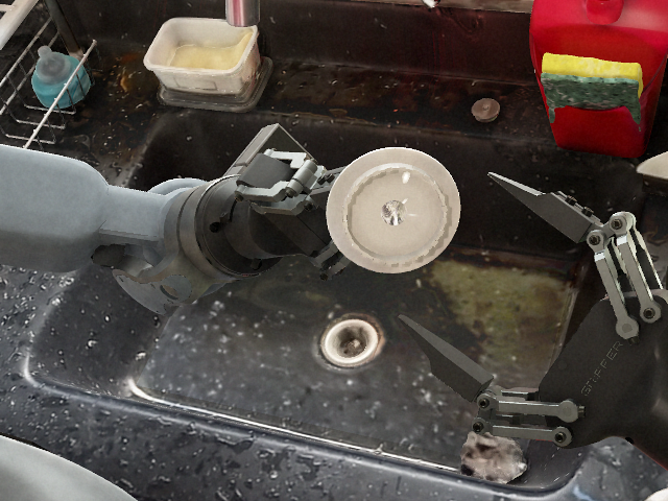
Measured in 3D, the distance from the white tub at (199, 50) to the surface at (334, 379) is 39.3 cm.
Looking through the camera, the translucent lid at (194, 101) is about 116.2 cm away.
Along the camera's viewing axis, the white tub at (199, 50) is 119.0 cm out.
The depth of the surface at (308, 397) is 104.6 cm.
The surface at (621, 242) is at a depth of 52.7 cm.
